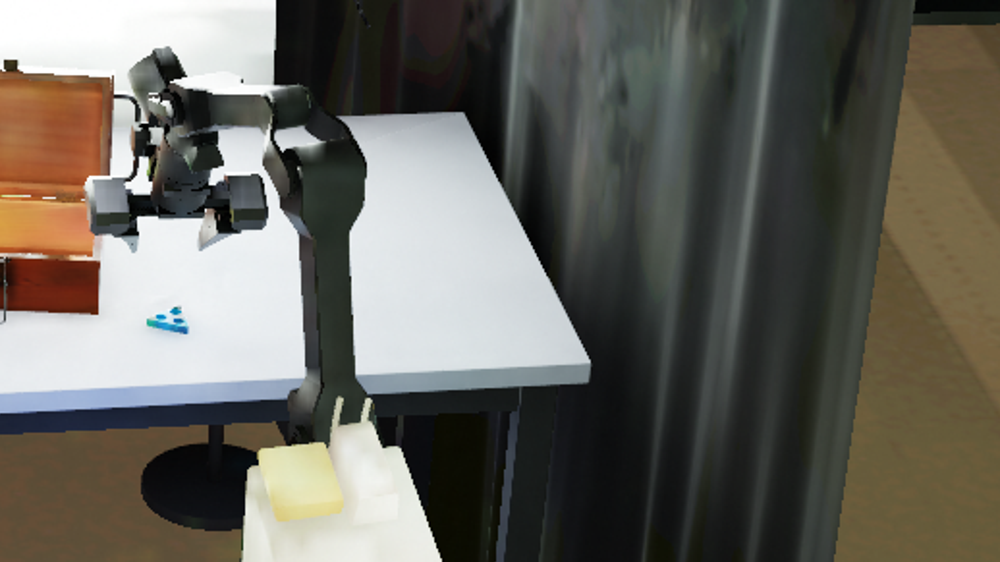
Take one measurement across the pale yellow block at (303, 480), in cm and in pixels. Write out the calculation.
True span ≈ 6.4 cm
Edges: (264, 486), (335, 476)
Span in the image = √((335 − 264)² + (486 − 476)²) = 72 px
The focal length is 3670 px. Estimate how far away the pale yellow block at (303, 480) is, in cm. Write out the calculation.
Depth = focal length × true span ÷ span in the image = 3670 × 6.4 ÷ 72 = 326.2 cm
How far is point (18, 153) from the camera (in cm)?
403.7
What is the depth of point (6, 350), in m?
3.880
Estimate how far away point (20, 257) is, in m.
3.913
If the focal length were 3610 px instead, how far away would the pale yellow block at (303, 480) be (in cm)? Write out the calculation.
Depth = focal length × true span ÷ span in the image = 3610 × 6.4 ÷ 72 = 320.9 cm
